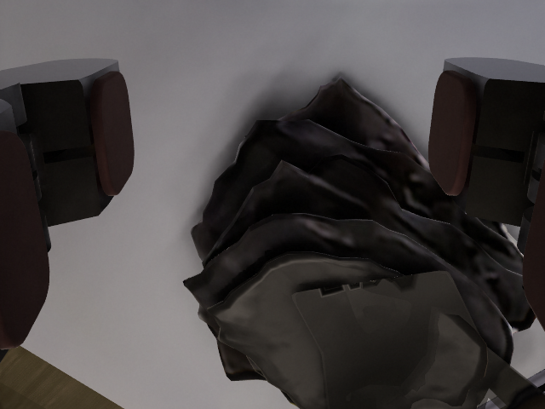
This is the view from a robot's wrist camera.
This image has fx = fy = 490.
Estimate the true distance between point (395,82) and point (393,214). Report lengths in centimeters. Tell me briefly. The actual distance between point (395,82) and point (393,214) is close to 8.1 centimeters.
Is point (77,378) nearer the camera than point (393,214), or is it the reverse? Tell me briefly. Of point (77,378) and point (393,214), the shallower in depth is point (393,214).
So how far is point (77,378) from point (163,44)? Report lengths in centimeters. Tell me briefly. Taking depth into account, point (77,378) and point (163,44) are 30.4 centimeters apart.
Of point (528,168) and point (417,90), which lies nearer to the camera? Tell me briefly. Between point (528,168) and point (417,90), the one that comes first in depth is point (528,168).
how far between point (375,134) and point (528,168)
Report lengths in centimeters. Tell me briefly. Point (528,168) lies at a distance from point (375,134) of about 18.5 centimeters.
